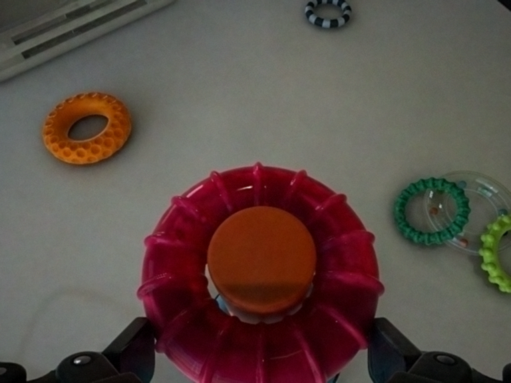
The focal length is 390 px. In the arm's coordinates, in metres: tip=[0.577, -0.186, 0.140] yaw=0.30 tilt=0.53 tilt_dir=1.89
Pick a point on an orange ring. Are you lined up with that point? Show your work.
Orange ring: at (86, 151)
Going straight down, the gripper lands at: (260, 369)
Offset right in the image ~ -0.169 m
Offset up in the image ~ 0.195 m
Image right, in the arm's axes = (cos(yaw), sin(yaw)) = (cos(0.30), sin(0.30)) = (0.955, 0.296)
Image up, in the arm's axes = (-sin(yaw), cos(yaw)) = (-0.296, 0.955)
Move = offset right * image right + offset up * image up = -0.169 * (0.955, 0.296) + 0.195 * (-0.296, 0.955) = (-0.219, 0.136) m
New position = tip + move = (0.577, -0.186) + (-0.219, 0.136) = (0.358, -0.050) m
Length of the move = sqrt((-0.219)**2 + 0.136**2) = 0.258 m
Lined up (within 0.02 m)? 0.258 >= 0.02, so no
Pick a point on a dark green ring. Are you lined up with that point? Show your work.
Dark green ring: at (456, 229)
Going straight down, the gripper lands at: (260, 369)
Offset right in the image ~ 0.164 m
Offset up in the image ~ 0.106 m
Image right, in the arm's axes = (cos(yaw), sin(yaw)) = (cos(0.30), sin(0.30)) = (0.955, 0.296)
Image up, in the arm's axes = (-sin(yaw), cos(yaw)) = (-0.296, 0.955)
Move = offset right * image right + offset up * image up = 0.164 * (0.955, 0.296) + 0.106 * (-0.296, 0.955) = (0.125, 0.150) m
New position = tip + move = (0.577, -0.186) + (0.125, 0.150) = (0.702, -0.036) m
Length of the move = sqrt(0.125**2 + 0.150**2) = 0.195 m
Lined up (within 0.02 m)? 0.195 >= 0.02, so no
